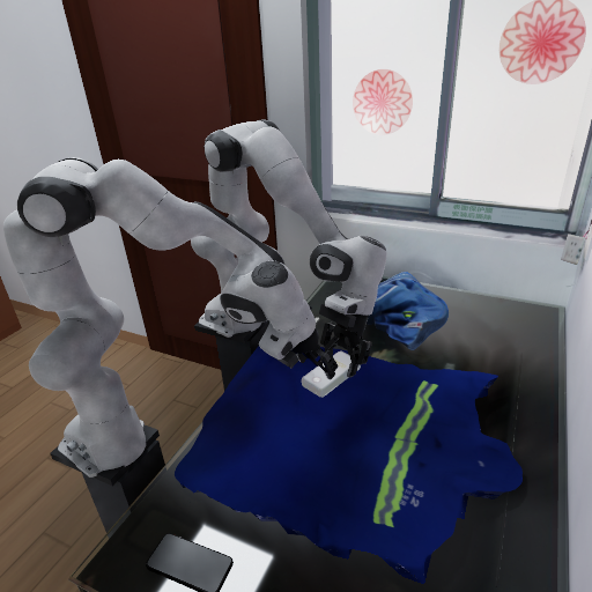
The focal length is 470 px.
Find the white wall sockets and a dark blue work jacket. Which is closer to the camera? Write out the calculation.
White wall sockets: pixel (571, 248), depth ≈ 151.7 cm
Dark blue work jacket: pixel (363, 460), depth ≈ 113.3 cm
Compare the depths: 113.3 < 151.7
Closer to the camera: dark blue work jacket
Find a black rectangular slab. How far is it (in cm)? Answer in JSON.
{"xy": [213, 568], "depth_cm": 92.7}
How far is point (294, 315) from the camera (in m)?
0.954
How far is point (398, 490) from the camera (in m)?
1.058
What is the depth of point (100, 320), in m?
1.023
